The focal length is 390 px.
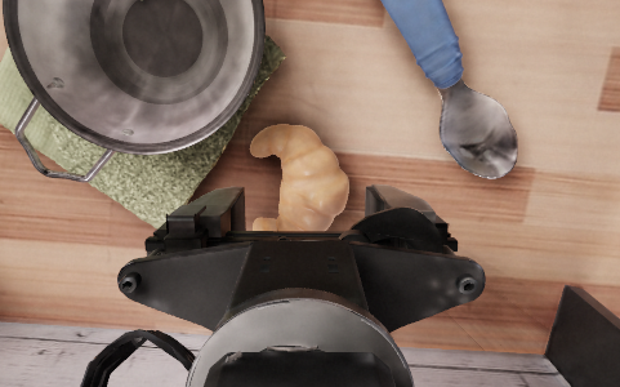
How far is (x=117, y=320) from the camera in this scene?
0.22 meters

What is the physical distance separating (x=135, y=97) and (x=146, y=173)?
0.121ft

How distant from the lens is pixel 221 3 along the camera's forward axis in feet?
0.54

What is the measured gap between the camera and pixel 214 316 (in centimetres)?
11.1

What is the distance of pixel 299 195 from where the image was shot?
178 millimetres

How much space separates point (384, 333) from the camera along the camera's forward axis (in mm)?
64

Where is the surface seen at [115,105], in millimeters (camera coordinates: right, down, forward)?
(-86, -39, 170)

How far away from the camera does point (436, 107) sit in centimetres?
19.0

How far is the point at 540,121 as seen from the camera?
19.2cm

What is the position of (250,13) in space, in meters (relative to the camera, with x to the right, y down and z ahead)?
(-0.023, -0.069, 0.148)

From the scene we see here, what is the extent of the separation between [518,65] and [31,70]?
211mm

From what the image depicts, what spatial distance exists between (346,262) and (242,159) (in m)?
0.12

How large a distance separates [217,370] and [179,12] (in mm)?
157

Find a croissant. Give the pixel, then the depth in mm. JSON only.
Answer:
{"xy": [315, 188], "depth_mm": 176}

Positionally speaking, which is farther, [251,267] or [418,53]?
[418,53]

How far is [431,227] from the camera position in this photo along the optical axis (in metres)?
0.12

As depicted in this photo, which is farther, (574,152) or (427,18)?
(574,152)
